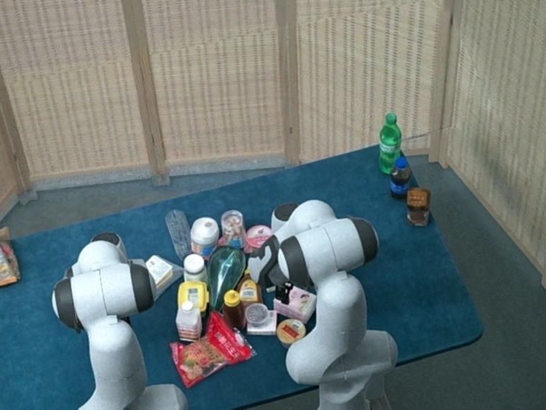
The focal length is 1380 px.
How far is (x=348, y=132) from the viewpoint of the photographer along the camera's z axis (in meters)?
4.815

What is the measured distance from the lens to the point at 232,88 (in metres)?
4.602

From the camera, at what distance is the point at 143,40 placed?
173.18 inches

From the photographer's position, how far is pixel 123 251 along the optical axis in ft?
10.988

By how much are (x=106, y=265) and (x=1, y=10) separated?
5.031 feet

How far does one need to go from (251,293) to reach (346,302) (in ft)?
2.549

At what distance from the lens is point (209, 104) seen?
4653mm

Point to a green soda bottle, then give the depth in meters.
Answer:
(389, 143), 3.846 meters

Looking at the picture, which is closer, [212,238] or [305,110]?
[212,238]

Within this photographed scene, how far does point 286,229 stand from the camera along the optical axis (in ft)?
10.246

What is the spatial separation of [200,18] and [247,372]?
4.227 feet

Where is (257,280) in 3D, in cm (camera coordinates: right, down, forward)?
(-3.9, 18.2, 332.5)

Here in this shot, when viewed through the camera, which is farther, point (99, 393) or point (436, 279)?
point (436, 279)

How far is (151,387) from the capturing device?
3101 mm

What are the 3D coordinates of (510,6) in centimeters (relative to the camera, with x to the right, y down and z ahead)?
(69.6, -58.2, 403.4)

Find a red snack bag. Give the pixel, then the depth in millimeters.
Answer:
[234,348], 3593 millimeters

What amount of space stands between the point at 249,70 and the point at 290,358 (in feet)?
5.277

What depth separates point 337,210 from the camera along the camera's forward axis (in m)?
3.886

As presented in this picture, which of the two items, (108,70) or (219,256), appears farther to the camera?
(108,70)
